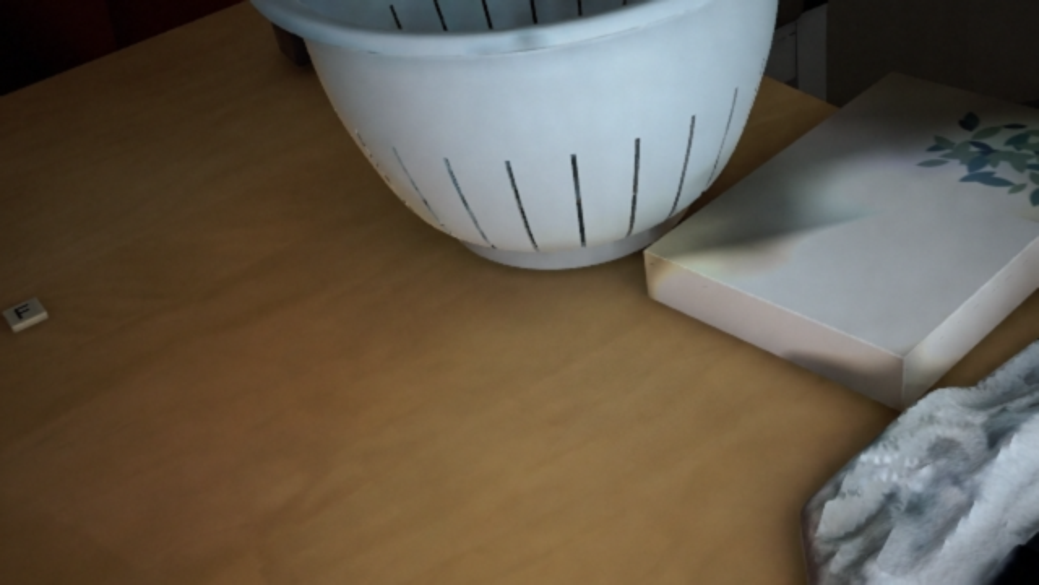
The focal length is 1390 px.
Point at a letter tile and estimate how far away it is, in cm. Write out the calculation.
Pixel: (31, 312)
Endpoints: (6, 323), (42, 307)
Size in the image = sqrt((42 - 6)^2 + (323 - 307)^2) = 39 px
True size: about 1.9 cm
Depth = focal length * true size / size in the image = 1390 * 1.9 / 39 = 67.7 cm
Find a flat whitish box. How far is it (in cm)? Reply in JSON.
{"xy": [754, 332], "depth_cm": 60.8}
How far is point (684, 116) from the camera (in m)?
0.596
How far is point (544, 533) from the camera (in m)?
0.540
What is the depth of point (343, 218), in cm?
74.7
